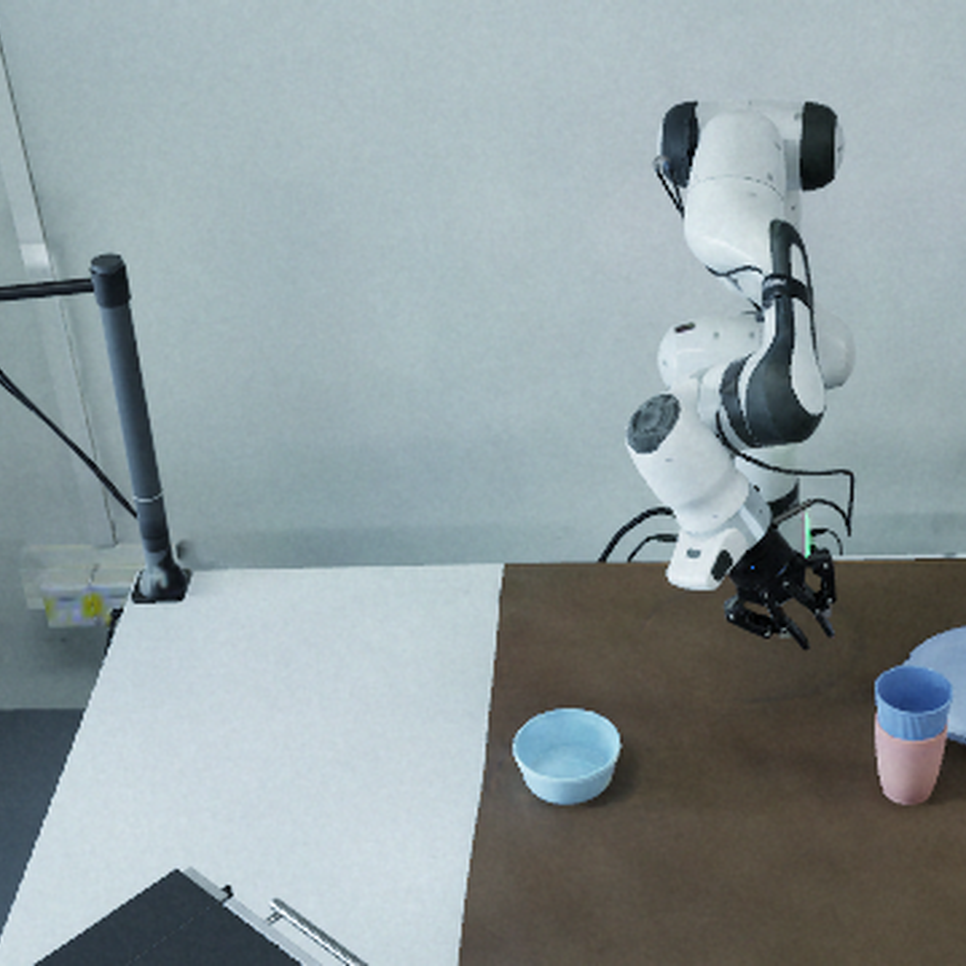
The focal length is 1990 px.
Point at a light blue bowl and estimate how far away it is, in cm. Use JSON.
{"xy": [583, 768], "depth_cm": 226.7}
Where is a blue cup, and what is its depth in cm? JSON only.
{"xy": [916, 699], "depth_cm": 219.5}
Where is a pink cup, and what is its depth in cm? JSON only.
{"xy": [910, 776], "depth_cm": 216.8}
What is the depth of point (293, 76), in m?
2.895
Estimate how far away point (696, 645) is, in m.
2.454
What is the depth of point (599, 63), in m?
2.868
